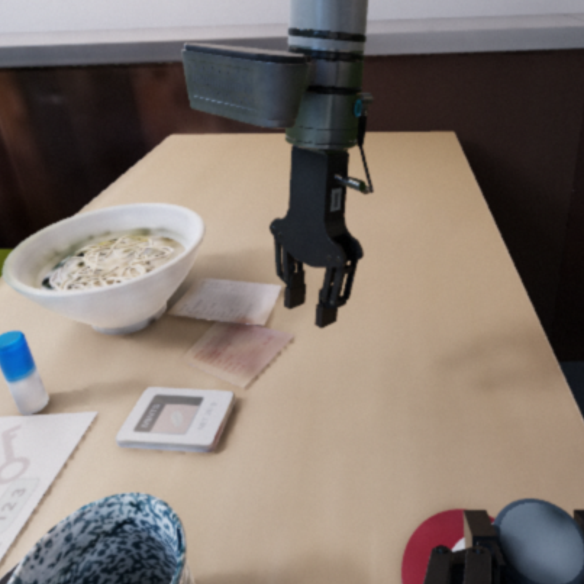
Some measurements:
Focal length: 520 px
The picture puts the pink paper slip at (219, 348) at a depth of 0.601 m.
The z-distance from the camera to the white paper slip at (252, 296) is 0.674 m.
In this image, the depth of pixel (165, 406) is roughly 0.532 m.
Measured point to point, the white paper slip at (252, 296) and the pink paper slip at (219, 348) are 0.096 m apart.
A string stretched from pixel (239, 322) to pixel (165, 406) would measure 0.133 m.
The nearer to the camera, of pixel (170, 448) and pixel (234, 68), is pixel (234, 68).
